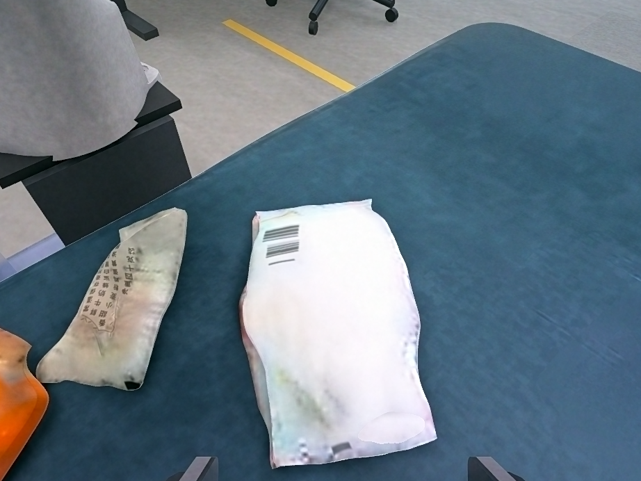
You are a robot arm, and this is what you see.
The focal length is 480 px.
Taking 100 millimeters as the threshold, is the white bag @ x=363, y=384 beyond it from the camera?
[A] No
[B] Yes
B
Can you tell how far the spot at x=538, y=208 is from the camera?
[A] 358 millimeters
[B] 194 millimeters
[C] 1218 millimeters
[D] 660 millimeters
A
Compared to the spot at x=322, y=241, how much farther from the lens is the spot at x=379, y=163?
[A] 47 millimeters
[B] 168 millimeters
[C] 88 millimeters
[D] 25 millimeters
C
Give me the range from the camera to the white packet @ x=138, y=304.
[A] 153 millimeters
[B] 530 millimeters
[C] 988 millimeters
[D] 285 millimeters
D
Please report the distance between the lens and the spot at x=40, y=48.
[A] 172 millimeters
[B] 357 millimeters
B
Distance of the spot at x=1, y=282 from the lens?
[A] 159 millimeters
[B] 327 millimeters
[C] 37 millimeters
[D] 77 millimeters
B
